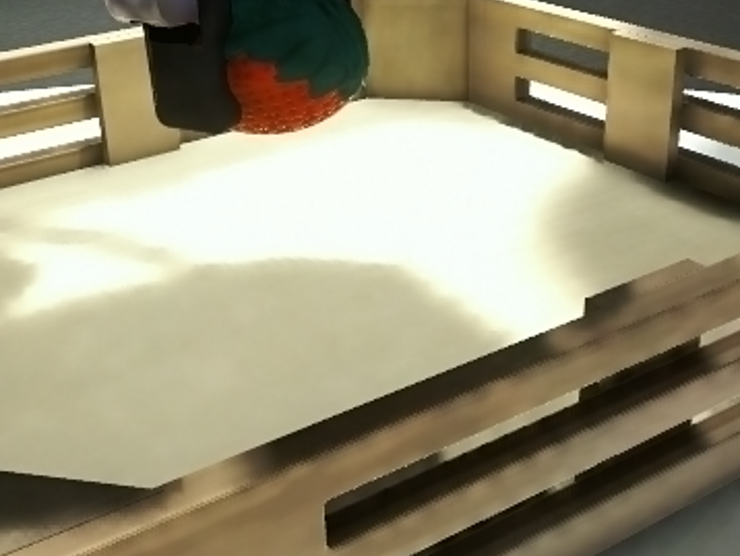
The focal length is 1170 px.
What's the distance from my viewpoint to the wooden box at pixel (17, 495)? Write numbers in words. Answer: eighteen centimetres
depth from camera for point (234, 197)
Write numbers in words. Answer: forty-two centimetres
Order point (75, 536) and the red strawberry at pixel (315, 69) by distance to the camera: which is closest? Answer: point (75, 536)
